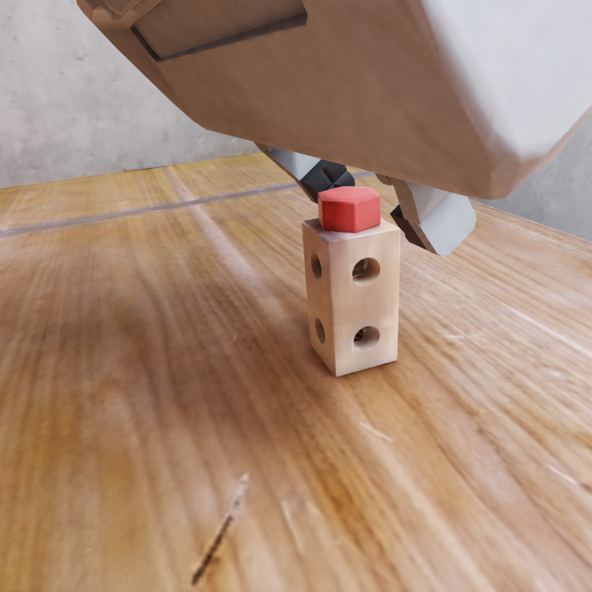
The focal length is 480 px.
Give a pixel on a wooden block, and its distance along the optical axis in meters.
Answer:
(357, 318), 0.192 meters

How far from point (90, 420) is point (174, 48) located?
0.14 m

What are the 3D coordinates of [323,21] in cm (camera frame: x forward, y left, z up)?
(7.7, -0.4, 4.4)

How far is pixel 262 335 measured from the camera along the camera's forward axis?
23.8 centimetres

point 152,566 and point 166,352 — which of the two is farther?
point 166,352

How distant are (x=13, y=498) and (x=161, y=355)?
86mm

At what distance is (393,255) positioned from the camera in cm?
18.6

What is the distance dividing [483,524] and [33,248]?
1.234 feet

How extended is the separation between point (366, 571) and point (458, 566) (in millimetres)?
24

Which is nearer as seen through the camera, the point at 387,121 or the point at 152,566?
the point at 387,121

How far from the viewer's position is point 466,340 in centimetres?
22.1

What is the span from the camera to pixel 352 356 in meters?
0.20

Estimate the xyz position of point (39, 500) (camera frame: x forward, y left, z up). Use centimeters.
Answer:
(15.5, 8.3, -6.7)

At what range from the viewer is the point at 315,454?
164mm

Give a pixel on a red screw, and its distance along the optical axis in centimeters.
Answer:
[348,200], 17.6 centimeters

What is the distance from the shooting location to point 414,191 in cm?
12.3

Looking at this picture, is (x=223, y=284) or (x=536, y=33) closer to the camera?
(x=536, y=33)

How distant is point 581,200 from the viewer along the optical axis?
3.100 feet

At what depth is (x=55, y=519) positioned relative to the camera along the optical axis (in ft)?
0.49
